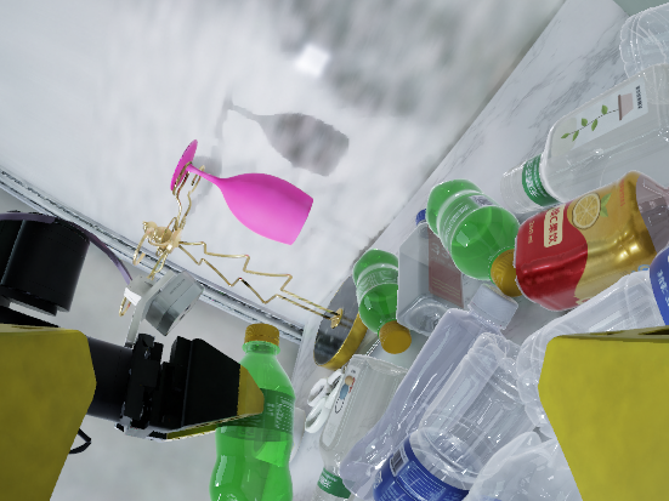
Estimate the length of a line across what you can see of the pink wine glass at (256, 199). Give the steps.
Real span ≈ 16.6 cm
Endpoints: (188, 165), (304, 223)
Span in the image = √((304 - 188)² + (223 - 165)²) = 130 px
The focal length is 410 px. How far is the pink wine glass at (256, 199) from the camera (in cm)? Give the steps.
Distance = focal length · real span / span in the image = 410 · 16.6 / 130 = 52.4 cm
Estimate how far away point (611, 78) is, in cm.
27.0
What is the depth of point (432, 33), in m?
0.467
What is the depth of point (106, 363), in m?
0.237
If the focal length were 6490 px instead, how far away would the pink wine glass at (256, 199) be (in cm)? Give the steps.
Distance = focal length · real span / span in the image = 6490 · 16.6 / 130 = 828.7 cm
